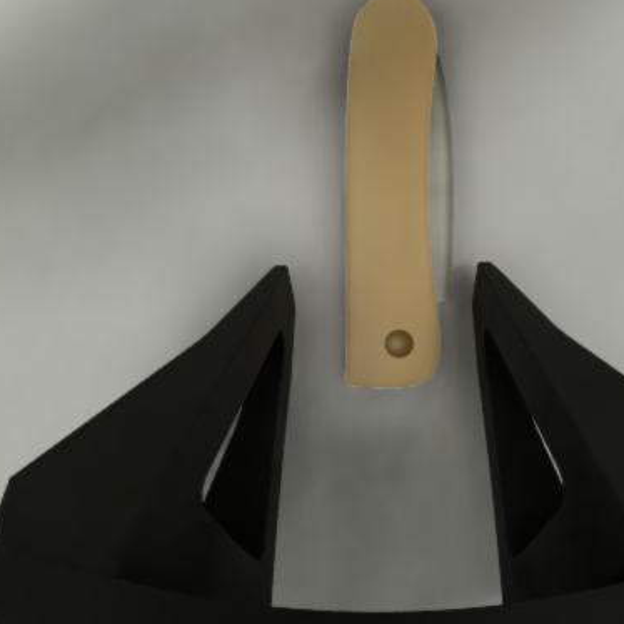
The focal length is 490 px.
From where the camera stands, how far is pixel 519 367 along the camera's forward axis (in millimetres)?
75

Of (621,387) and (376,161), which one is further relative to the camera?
(376,161)

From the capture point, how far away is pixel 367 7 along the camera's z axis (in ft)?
0.351

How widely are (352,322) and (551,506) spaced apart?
0.196ft

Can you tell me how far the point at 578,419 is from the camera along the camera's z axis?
5.3 centimetres

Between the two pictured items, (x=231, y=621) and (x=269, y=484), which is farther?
(x=269, y=484)

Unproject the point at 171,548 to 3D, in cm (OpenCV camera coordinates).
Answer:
(-1.7, 2.9, 5.4)

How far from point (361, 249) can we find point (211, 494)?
0.209 ft

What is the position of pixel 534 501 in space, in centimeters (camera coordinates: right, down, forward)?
(4.2, 3.9, 8.7)

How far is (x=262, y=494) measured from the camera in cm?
9.6

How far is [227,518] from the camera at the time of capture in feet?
0.311

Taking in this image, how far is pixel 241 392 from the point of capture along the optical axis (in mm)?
79

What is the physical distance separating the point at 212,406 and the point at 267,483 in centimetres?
3.6

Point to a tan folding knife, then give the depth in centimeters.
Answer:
(401, 166), 10.9 centimeters

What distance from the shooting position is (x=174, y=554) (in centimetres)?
5.4

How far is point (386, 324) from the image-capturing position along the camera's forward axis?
0.113 metres

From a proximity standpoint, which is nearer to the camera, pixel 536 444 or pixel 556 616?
pixel 556 616
